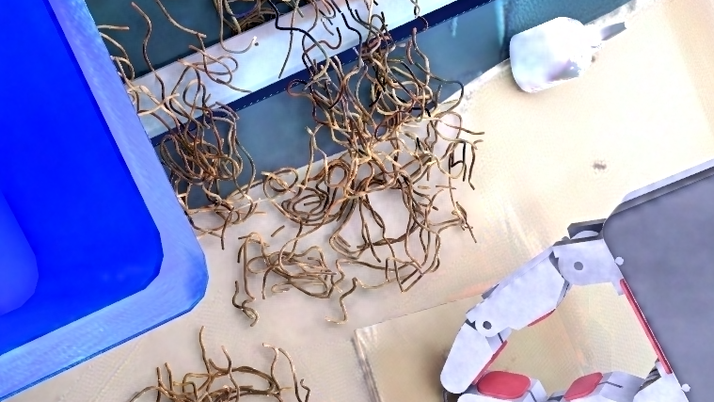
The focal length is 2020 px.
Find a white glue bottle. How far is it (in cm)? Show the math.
Position in the image: (536, 71)
Edges: (558, 16), (580, 76)
Apparent span = √((580 − 558)² + (76 − 16)²) = 64 px
Actual span ≈ 4.2 cm
Depth = focal length × actual span ÷ apparent span = 2020 × 4.2 ÷ 64 = 132.6 cm
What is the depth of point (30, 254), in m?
1.10
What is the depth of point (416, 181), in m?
1.32
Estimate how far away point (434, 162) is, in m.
1.31
